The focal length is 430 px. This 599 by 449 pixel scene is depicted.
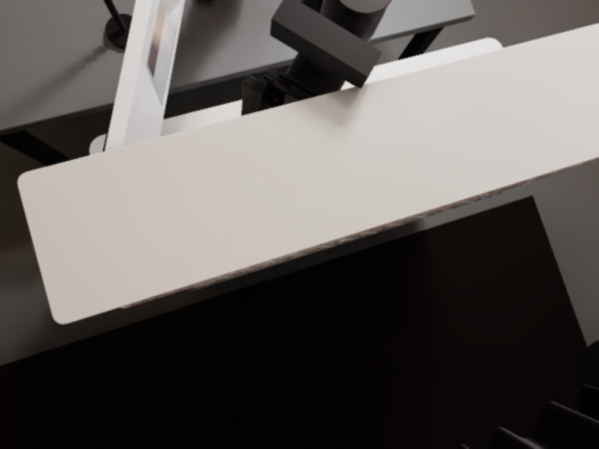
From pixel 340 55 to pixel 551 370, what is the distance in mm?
1396

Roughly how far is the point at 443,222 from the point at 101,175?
1.204 metres

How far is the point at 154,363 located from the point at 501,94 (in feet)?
3.746

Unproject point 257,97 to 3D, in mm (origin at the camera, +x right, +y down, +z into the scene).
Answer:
(-38, -116, 391)

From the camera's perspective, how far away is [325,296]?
129.1cm

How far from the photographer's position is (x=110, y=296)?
324 millimetres

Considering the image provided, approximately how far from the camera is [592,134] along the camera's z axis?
38.8cm

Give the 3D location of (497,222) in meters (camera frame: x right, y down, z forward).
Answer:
(0.642, -0.008, 1.383)

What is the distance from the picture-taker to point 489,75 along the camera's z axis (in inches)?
15.07

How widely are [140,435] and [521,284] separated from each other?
1233mm

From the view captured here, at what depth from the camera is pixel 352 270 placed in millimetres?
1310

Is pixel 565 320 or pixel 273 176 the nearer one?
pixel 273 176

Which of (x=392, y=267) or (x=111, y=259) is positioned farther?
(x=392, y=267)

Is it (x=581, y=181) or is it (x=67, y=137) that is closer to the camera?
(x=67, y=137)

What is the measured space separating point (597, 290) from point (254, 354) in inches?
44.69

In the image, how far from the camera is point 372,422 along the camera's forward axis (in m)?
1.265

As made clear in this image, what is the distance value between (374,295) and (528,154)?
0.972 meters

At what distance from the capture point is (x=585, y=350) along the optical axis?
1368 mm

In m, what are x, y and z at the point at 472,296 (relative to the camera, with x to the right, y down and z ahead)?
(0.544, 0.226, 1.345)

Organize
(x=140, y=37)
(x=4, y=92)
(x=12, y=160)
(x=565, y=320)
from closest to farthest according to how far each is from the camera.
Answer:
1. (x=140, y=37)
2. (x=4, y=92)
3. (x=12, y=160)
4. (x=565, y=320)

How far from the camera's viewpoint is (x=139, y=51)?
36.5 centimetres

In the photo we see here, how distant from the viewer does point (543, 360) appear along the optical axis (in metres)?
1.348

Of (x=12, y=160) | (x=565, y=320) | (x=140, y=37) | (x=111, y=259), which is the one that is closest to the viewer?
(x=111, y=259)
